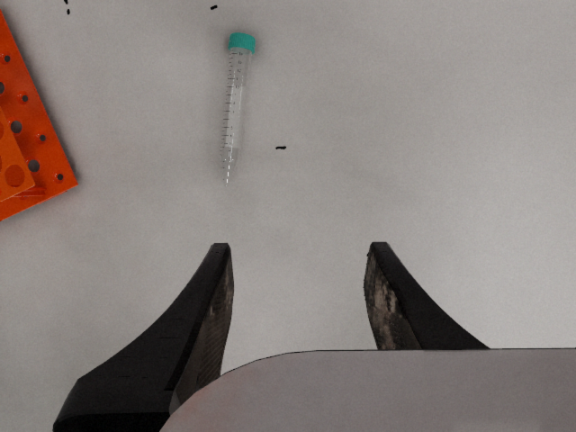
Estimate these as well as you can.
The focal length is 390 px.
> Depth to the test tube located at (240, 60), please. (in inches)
11.8 inches
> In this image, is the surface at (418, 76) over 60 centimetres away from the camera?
No
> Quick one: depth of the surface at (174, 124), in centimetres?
32.9 centimetres
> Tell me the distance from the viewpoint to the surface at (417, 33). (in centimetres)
30.4 centimetres
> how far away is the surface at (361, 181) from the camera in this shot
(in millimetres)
317 millimetres
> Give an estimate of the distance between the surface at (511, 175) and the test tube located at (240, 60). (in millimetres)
229 millimetres
